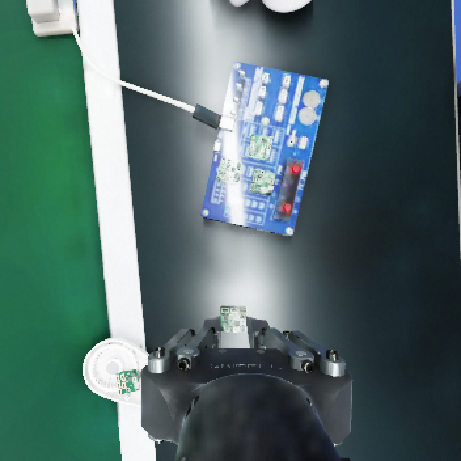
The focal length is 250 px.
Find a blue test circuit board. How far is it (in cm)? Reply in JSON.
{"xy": [292, 111], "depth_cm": 26.5}
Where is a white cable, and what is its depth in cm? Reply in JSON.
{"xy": [202, 114], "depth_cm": 25.9}
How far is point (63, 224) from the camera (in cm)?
29.5
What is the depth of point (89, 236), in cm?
29.5
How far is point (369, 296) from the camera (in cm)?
28.9
